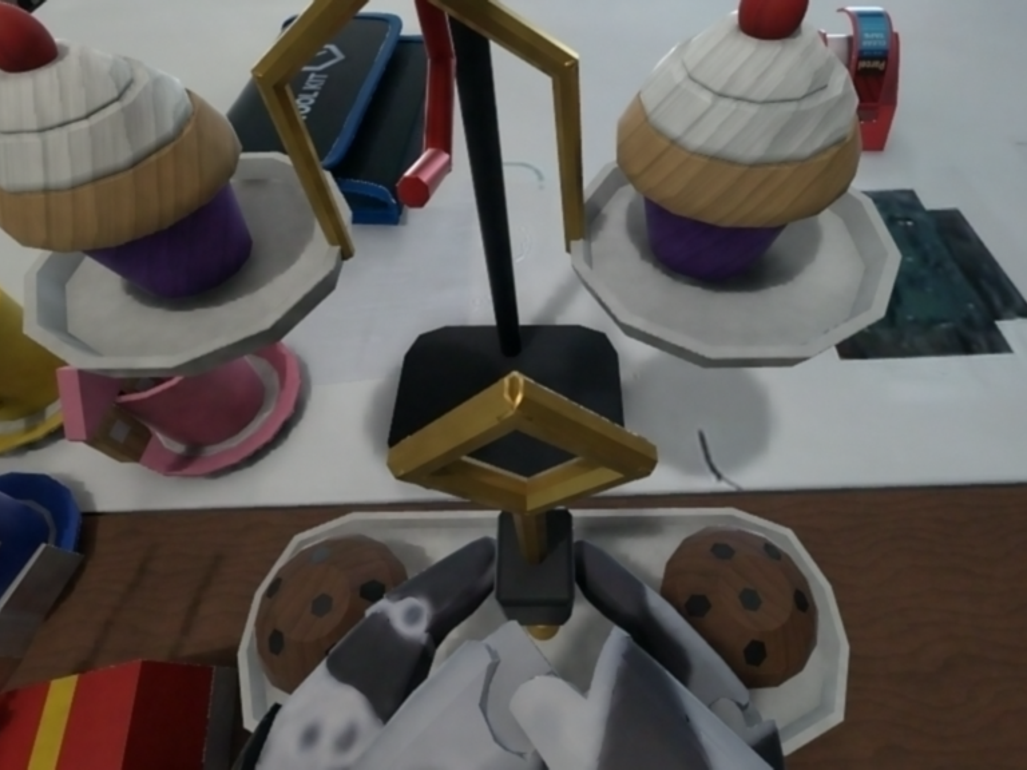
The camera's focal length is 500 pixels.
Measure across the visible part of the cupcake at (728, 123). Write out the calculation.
Physical size ~ 4.1 cm
Endpoints: (676, 45), (794, 221)
Apparent size = sqrt((794 - 676)**2 + (221 - 45)**2) = 212 px
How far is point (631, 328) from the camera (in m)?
0.107
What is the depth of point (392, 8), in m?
0.565
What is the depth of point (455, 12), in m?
0.080
